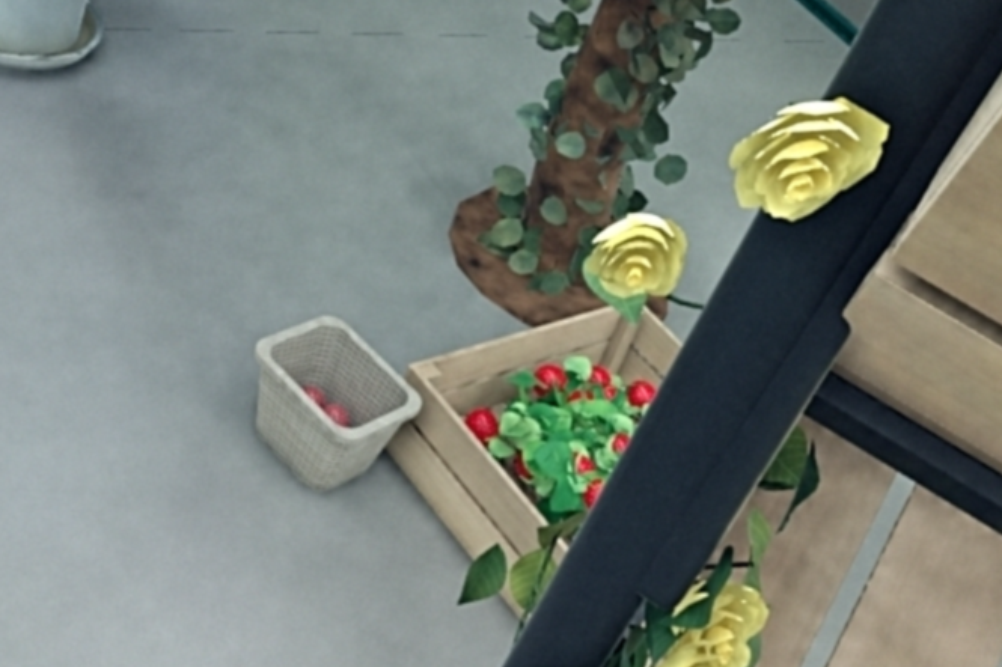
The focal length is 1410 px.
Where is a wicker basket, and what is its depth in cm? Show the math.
Position in the image: (320, 357)
Opposite edges: (262, 340), (376, 454)
Span in pixels = √((376 − 262)² + (454 − 340)²) = 161 px
True span ≈ 20.6 cm
Depth = focal length × true span / span in pixels = 1410 × 20.6 / 161 = 180.4 cm
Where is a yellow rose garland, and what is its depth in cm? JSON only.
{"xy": [705, 634], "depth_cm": 39.5}
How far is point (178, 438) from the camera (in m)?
1.780
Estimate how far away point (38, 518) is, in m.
1.608
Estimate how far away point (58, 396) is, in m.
1.763
